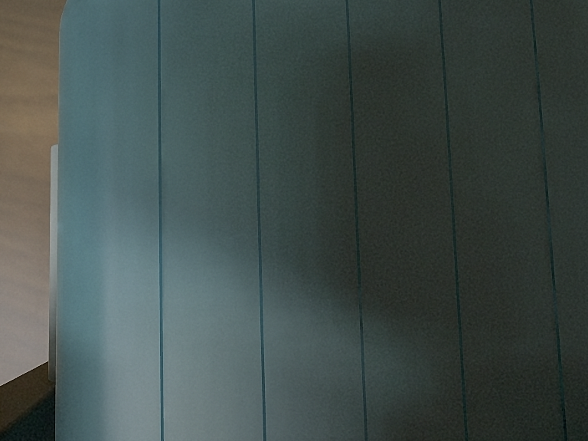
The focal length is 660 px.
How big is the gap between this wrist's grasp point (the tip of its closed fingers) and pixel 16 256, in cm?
11.0

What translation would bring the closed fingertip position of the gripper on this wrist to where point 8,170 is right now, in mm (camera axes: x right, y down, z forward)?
(-84, -39, 76)

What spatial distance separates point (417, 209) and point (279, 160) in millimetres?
16

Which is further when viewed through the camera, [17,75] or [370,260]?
[17,75]

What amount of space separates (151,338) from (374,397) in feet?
0.079

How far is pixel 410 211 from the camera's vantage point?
2.80 inches

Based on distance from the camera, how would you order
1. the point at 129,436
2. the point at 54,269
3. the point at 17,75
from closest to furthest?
the point at 129,436 < the point at 54,269 < the point at 17,75

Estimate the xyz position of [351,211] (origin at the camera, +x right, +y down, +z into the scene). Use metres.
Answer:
(0.006, -0.001, 0.071)

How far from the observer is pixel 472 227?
0.071 meters

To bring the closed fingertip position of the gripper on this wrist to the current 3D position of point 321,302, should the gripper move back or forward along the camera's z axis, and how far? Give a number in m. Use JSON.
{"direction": "back", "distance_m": 0.038}

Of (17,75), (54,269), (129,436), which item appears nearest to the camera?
(129,436)

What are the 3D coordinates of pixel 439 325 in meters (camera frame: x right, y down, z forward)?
(0.015, 0.011, 0.070)

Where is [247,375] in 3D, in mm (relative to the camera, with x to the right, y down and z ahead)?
(-5, 16, 68)

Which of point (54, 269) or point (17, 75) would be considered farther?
point (17, 75)

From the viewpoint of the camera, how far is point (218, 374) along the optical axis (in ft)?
0.224

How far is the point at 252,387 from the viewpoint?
2.69 inches

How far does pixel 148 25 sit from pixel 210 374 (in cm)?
3.9

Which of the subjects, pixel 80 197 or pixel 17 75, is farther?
pixel 17 75

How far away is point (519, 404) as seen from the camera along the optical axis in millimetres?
69

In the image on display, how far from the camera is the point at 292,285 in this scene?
0.229 ft

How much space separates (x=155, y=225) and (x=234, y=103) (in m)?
0.016

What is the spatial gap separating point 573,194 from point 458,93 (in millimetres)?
17

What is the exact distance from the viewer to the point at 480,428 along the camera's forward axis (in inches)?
2.70

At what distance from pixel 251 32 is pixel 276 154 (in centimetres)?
1.4

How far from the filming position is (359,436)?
6.8 centimetres

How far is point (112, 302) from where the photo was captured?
69mm

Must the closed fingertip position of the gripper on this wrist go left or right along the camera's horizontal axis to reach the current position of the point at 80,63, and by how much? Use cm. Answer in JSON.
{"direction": "left", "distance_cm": 2.8}
